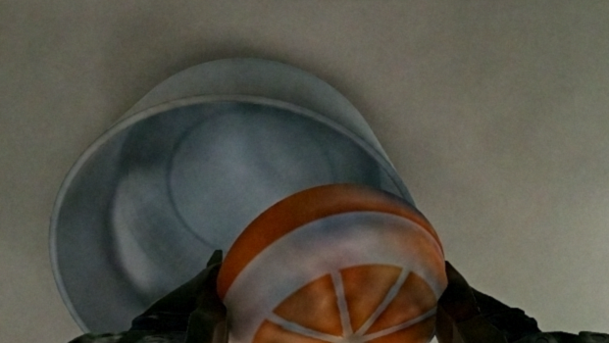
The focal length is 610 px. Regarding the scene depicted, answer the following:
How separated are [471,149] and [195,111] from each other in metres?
0.102

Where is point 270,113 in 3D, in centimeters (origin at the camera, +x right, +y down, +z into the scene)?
(-1.2, -2.0, 21.3)

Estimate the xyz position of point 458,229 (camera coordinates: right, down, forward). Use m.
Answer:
(0.062, 0.023, 0.243)

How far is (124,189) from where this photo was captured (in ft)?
0.730

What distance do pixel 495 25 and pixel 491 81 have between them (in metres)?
0.020

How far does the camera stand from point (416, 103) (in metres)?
0.217

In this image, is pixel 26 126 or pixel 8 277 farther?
pixel 8 277

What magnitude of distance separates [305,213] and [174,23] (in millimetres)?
100

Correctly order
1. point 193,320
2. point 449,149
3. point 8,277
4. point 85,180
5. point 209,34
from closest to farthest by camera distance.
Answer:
point 193,320, point 85,180, point 209,34, point 449,149, point 8,277

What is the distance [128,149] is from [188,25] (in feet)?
0.161

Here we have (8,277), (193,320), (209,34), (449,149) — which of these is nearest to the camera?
(193,320)

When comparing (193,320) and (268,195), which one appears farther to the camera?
(268,195)

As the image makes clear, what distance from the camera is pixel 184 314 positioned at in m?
0.130

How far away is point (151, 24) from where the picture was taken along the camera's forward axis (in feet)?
0.663

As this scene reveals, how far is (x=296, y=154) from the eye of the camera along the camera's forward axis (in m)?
0.220

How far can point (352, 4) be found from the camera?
20.0 cm

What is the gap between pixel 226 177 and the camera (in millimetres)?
224

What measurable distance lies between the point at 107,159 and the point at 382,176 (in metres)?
0.092

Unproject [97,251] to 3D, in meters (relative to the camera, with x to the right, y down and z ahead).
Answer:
(-0.068, 0.026, 0.201)

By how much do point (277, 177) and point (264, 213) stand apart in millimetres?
82

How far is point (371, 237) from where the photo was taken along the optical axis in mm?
129

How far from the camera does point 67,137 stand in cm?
22.0

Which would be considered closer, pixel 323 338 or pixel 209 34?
pixel 323 338
